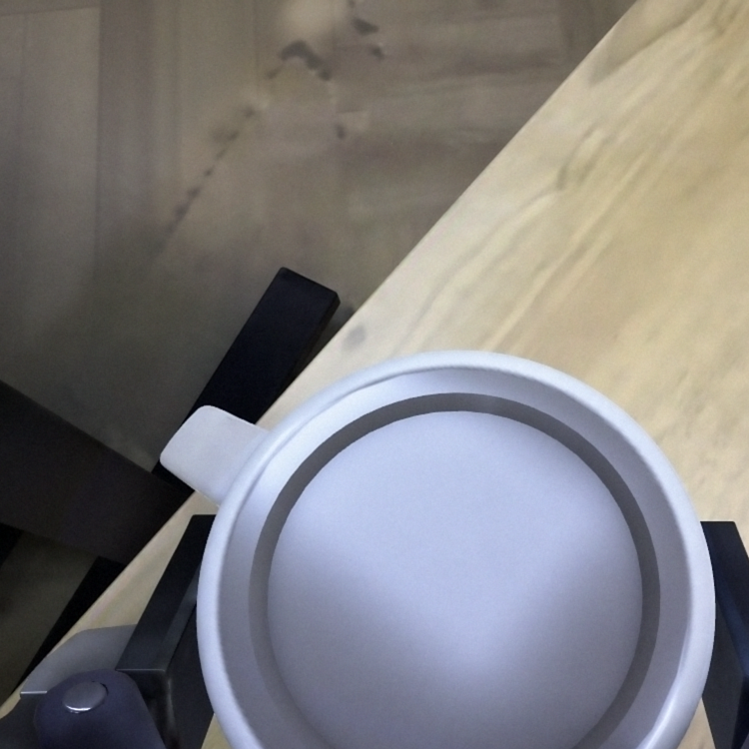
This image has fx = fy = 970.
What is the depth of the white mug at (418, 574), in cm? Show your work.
Real size ≈ 6.7 cm
Endpoints: (199, 574), (712, 574)
Apparent size = 712 - 199 = 513 px
Distance from the camera = focal length * real size / apparent size = 970 * 6.7 / 513 = 12.7 cm
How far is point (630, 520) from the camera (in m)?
0.128
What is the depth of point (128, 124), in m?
1.113
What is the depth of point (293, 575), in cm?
12.7
